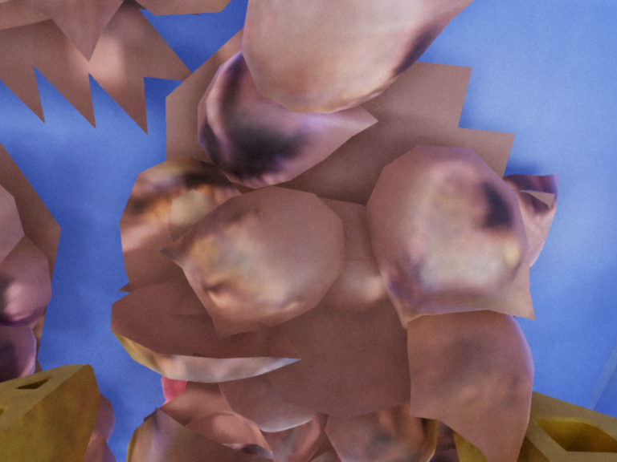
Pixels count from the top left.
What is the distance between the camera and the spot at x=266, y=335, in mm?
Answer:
69
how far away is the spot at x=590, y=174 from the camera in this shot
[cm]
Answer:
9.6
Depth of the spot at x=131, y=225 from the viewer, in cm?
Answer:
7.6
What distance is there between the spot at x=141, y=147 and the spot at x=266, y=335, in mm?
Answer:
54
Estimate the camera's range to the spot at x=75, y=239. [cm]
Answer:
9.9
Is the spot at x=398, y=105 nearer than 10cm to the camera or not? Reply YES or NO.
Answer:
YES
